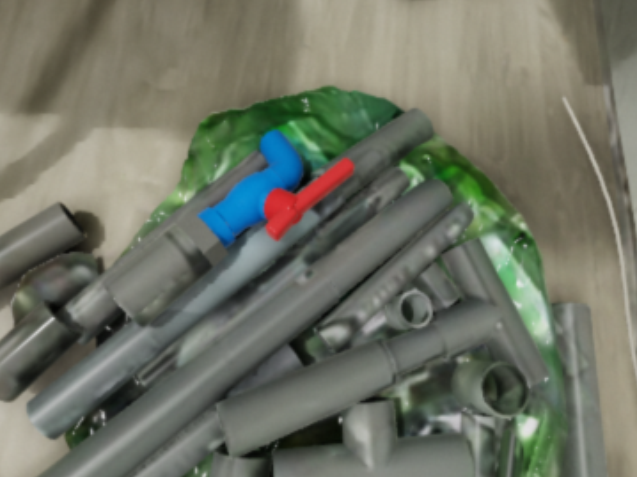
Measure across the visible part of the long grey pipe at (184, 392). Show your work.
True size: about 2.5 cm
Opposite edges: (170, 374), (201, 414)
Apparent size = sqrt((201 - 170)^2 + (414 - 374)^2) = 51 px
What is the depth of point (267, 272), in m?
0.27
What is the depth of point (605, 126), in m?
0.36
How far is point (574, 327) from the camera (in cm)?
28.1
